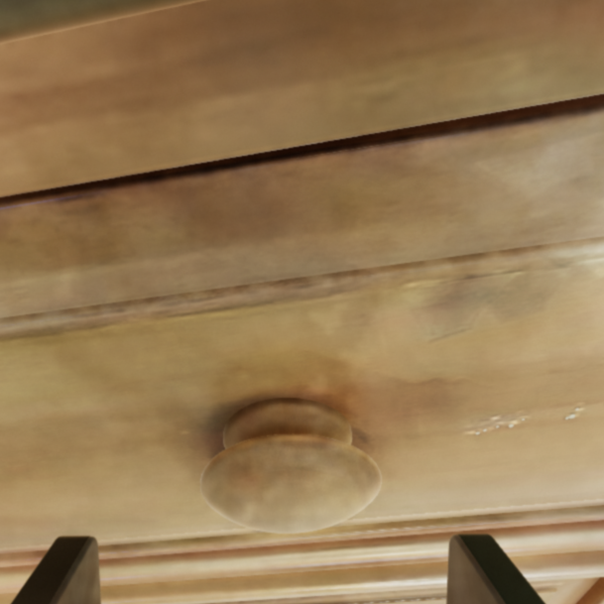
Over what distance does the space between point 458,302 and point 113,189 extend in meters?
0.071

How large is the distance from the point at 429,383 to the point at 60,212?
3.55 inches

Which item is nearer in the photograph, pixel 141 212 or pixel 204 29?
pixel 204 29

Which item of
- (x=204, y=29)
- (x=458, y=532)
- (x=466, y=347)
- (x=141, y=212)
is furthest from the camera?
(x=458, y=532)

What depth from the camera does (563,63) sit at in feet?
0.265

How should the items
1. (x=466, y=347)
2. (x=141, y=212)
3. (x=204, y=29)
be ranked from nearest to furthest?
(x=204, y=29) → (x=141, y=212) → (x=466, y=347)

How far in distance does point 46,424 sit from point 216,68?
102 millimetres

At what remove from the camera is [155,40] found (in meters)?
0.073

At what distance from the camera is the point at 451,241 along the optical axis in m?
0.101

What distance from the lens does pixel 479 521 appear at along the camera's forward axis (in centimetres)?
19.9

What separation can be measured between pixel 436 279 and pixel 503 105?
0.033 m

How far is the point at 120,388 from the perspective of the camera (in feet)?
0.399

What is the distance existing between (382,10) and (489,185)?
3.7 centimetres

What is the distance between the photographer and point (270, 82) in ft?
0.258

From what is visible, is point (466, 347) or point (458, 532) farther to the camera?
point (458, 532)

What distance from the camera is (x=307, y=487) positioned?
0.116m

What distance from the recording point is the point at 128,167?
86 mm

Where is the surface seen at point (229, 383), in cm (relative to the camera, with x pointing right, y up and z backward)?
(-1.8, -2.0, -12.3)

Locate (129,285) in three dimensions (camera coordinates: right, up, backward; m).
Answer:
(-0.035, 0.003, -0.103)

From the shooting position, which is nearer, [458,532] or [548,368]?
[548,368]

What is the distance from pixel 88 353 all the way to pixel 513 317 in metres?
0.092

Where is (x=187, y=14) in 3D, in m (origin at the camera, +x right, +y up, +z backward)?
(-0.016, 0.039, -0.071)

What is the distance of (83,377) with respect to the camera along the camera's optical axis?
0.387 ft
